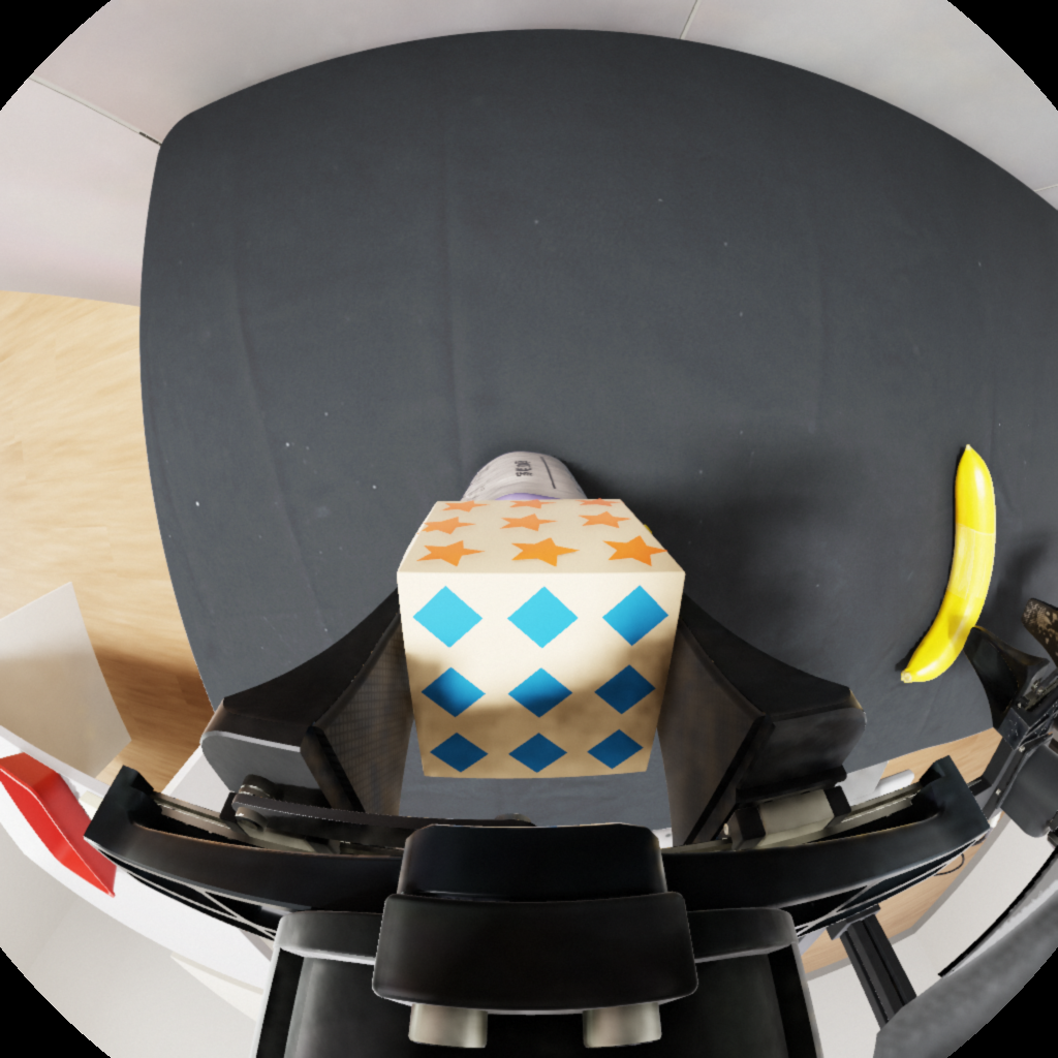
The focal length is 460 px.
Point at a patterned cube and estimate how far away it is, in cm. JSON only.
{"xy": [553, 604], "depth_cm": 8.8}
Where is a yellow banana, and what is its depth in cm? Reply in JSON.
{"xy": [979, 498], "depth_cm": 21.9}
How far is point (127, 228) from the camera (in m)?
0.31
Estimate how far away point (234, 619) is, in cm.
27.6
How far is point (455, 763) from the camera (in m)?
0.10
